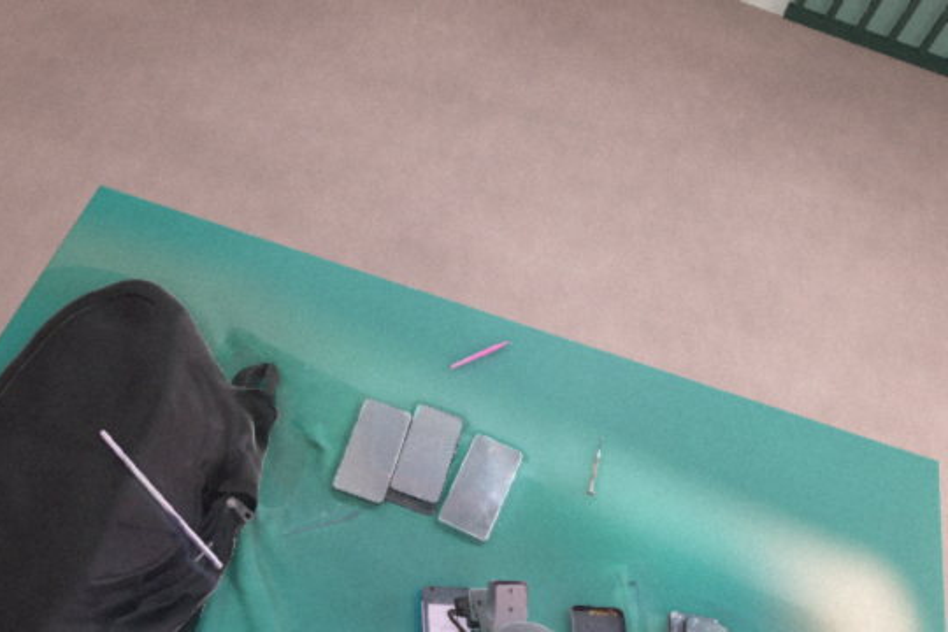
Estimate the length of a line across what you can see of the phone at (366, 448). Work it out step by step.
Physical size ≈ 7.8 cm
Endpoints: (347, 442), (398, 460)
Apparent size = √((398 - 347)² + (460 - 442)²) = 54 px
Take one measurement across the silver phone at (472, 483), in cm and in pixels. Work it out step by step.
Physical size ≈ 7.5 cm
Endpoints: (456, 476), (504, 498)
Apparent size = √((504 - 456)² + (498 - 476)²) = 53 px
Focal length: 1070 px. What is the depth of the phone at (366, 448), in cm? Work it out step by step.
Depth = focal length × physical size / apparent size = 1070 × 7.8 / 54 = 154.6 cm
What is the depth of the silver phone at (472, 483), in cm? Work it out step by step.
Depth = focal length × physical size / apparent size = 1070 × 7.5 / 53 = 151.4 cm
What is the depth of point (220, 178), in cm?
293.0
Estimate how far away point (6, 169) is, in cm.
283.3
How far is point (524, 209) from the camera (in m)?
3.03
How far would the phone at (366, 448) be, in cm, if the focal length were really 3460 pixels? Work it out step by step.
Depth = focal length × physical size / apparent size = 3460 × 7.8 / 54 = 499.8 cm
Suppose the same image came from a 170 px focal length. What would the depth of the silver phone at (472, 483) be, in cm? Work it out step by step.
Depth = focal length × physical size / apparent size = 170 × 7.5 / 53 = 24.1 cm
